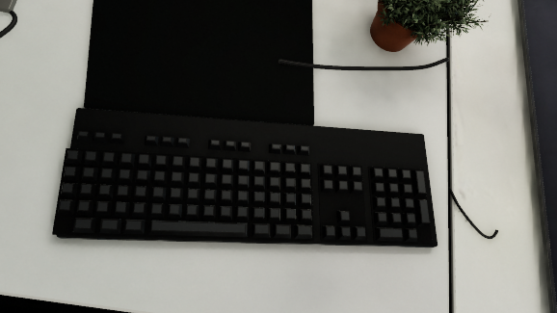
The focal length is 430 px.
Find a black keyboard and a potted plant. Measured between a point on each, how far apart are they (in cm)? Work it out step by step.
Black keyboard: at (126, 153), depth ≈ 49.9 cm
Potted plant: at (411, 10), depth ≈ 53.0 cm
Difference in the image plane ≈ 38.5 cm
Depth difference = 53.0 - 49.9 = 3.1 cm
Straight-line distance = √(difference in the image plane² + depth difference²) = √(38.5² + 3.1²) = 38.6 cm
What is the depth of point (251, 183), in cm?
52.2
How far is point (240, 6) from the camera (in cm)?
61.5
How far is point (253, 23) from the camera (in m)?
0.610
